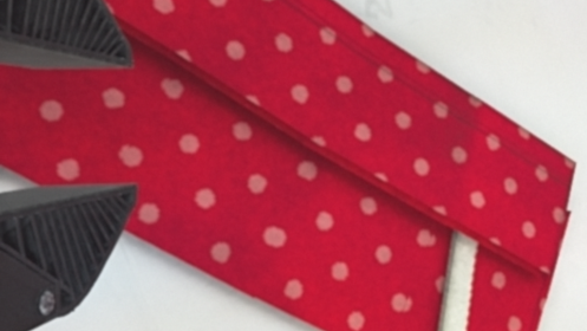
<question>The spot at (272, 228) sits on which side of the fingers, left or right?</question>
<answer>right</answer>
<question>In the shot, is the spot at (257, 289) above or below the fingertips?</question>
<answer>Below</answer>
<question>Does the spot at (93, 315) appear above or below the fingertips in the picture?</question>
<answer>Below</answer>
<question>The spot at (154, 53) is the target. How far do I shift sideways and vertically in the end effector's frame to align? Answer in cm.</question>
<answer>left: 3.7; up: 3.4</answer>
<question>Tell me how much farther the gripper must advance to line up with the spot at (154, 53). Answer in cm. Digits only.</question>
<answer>13.2</answer>
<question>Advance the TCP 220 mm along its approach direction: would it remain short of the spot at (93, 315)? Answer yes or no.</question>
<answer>No</answer>
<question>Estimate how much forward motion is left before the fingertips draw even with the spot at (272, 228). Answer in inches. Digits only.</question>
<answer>5.8</answer>
